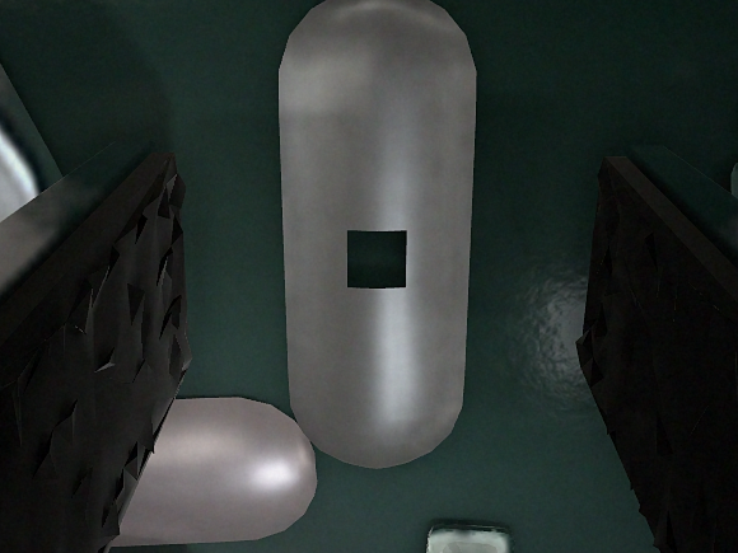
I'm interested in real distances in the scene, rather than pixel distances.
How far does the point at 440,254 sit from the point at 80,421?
0.049 meters

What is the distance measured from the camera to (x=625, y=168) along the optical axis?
0.273ft

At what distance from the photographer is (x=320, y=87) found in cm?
9.3

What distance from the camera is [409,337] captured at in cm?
10.2

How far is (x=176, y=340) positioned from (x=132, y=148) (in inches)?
0.71

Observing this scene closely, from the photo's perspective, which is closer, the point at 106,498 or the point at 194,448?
the point at 106,498

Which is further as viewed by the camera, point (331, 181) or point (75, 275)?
point (331, 181)

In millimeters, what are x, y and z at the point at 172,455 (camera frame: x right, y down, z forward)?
(-23, 21, 108)

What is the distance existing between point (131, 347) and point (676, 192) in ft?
0.143

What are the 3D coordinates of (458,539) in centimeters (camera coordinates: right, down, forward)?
(1.1, 3.2, 11.4)

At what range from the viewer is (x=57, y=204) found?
0.228 feet

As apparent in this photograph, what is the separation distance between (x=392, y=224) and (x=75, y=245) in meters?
0.041

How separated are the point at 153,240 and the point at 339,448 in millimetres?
40

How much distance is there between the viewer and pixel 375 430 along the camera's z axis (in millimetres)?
106

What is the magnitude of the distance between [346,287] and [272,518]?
31mm

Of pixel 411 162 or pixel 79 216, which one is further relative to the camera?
pixel 411 162

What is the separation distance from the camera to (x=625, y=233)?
7.7 centimetres

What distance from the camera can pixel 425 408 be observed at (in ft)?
0.349

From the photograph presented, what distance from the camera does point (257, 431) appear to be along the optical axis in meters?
0.108

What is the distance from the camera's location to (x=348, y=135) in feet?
0.309

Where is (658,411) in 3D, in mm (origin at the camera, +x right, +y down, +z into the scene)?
(21, 10, 68)
